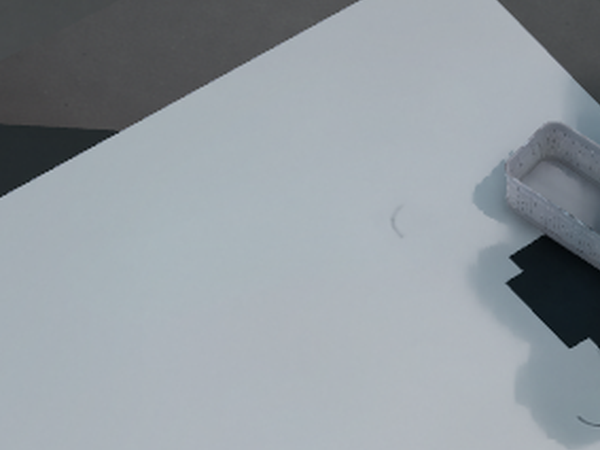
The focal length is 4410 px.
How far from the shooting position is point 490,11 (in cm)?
465.6

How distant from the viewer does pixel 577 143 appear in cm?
450.1

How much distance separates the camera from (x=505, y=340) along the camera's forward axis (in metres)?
4.402

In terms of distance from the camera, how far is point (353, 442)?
4.314m

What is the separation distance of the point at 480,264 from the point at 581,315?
4.60 inches

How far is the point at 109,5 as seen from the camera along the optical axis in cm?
559.7

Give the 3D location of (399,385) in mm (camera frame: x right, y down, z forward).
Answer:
(99, 158, 4359)

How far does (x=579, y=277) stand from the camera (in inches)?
175.46

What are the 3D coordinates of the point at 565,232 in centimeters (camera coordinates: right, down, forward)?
(26.8, 0.8, 446.0)

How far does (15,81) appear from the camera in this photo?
5511 mm

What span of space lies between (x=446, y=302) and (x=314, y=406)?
18.8cm

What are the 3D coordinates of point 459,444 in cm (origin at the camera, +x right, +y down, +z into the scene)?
(15.6, 21.5, 432.2)

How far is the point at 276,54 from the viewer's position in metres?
4.597

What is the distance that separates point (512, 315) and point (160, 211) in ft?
1.219

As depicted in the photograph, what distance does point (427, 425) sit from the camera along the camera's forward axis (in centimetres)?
433.3

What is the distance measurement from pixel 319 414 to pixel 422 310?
0.168 m

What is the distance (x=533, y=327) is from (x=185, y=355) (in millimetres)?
352
